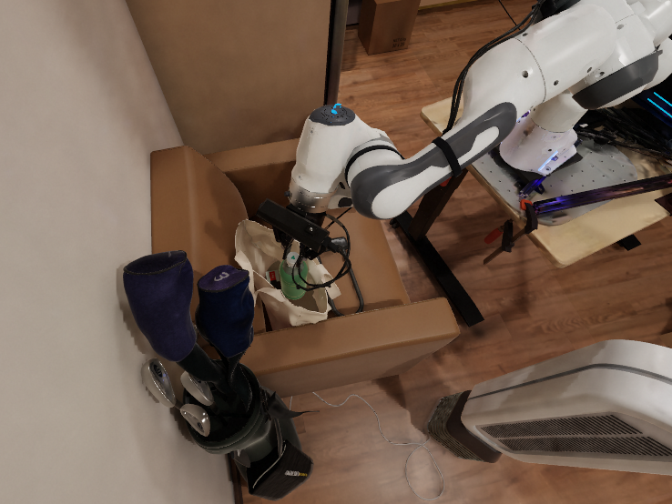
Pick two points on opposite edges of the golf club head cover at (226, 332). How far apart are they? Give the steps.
True size ≈ 24.6 cm
Opposite edges: (223, 264), (230, 387)
Size in pixels = √((230 - 223)² + (387 - 264)²) = 123 px
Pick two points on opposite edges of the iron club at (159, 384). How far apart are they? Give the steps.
True size ≈ 9.8 cm
Opposite edges: (147, 361), (171, 407)
Size in pixels = √((171 - 147)² + (407 - 361)²) = 52 px
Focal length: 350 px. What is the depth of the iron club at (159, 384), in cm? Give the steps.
Distance = focal length · true size / size in pixels = 350 · 9.8 / 52 = 66.0 cm
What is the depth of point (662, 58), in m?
0.710
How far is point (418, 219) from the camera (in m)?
1.625
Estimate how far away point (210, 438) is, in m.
0.800
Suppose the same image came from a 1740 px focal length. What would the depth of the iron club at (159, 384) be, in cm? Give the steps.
Distance = focal length · true size / size in pixels = 1740 · 9.8 / 52 = 327.9 cm
